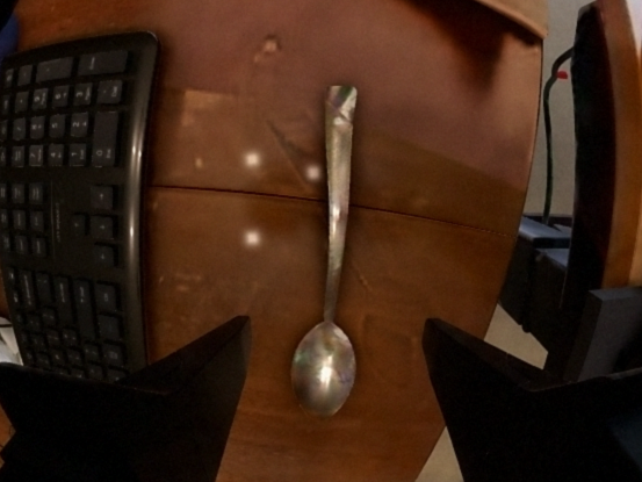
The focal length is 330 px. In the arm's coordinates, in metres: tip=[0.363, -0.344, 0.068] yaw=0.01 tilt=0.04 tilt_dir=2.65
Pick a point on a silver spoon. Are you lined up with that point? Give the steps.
Silver spoon: at (315, 361)
Going straight down, the gripper lands at: (333, 260)
Offset right in the image: about -0.009 m
Offset up in the image: about -0.074 m
Image right, in the arm's axes = (cos(yaw), sin(yaw)) = (cos(0.01), sin(0.01)) = (1.000, 0.010)
Image up, in the arm's axes = (-sin(yaw), cos(yaw)) = (-0.010, 1.000)
Move = offset right * image right + offset up * image up = -0.009 * (1.000, 0.010) + (-0.074) * (-0.010, 1.000) = (-0.008, -0.074) m
Goal = tip + move = (0.363, -0.344) + (-0.008, -0.074) = (0.355, -0.418) m
Distance to move = sqrt((-0.008)^2 + (-0.074)^2) = 0.074 m
Lined up (within 0.02 m)? 0.074 >= 0.02, so no
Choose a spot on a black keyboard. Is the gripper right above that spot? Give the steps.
Black keyboard: at (91, 319)
Going straight down, the gripper lands at: (333, 260)
Offset right in the image: about -0.169 m
Offset up in the image: about -0.044 m
Image right, in the arm's axes = (cos(yaw), sin(yaw)) = (cos(0.01), sin(0.01)) = (1.000, 0.010)
Image up, in the arm's axes = (-sin(yaw), cos(yaw)) = (-0.010, 1.000)
Move = offset right * image right + offset up * image up = -0.169 * (1.000, 0.010) + (-0.044) * (-0.010, 1.000) = (-0.169, -0.046) m
Goal = tip + move = (0.363, -0.344) + (-0.169, -0.046) = (0.194, -0.390) m
Distance to move = sqrt((-0.169)^2 + (-0.046)^2) = 0.175 m
Lined up (within 0.02 m)? 0.175 >= 0.02, so no
